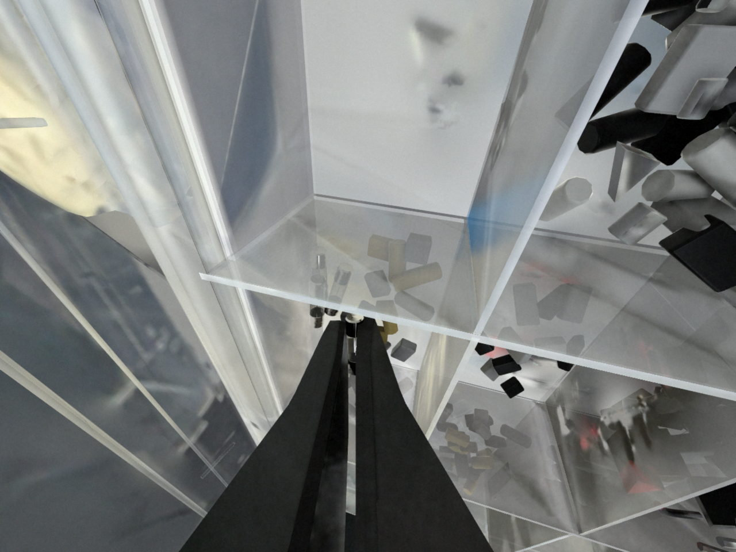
Estimate depth: the small black block at (496, 370). Say it as you would aloud. eight centimetres
what depth is the surface at (719, 26) at
Say it as you would aloud. three centimetres
How do the surface at (408, 343) and the surface at (610, 99) compare, which is closer to the camera? the surface at (610, 99)
the depth at the surface at (679, 172)? Say it as you would aloud. four centimetres
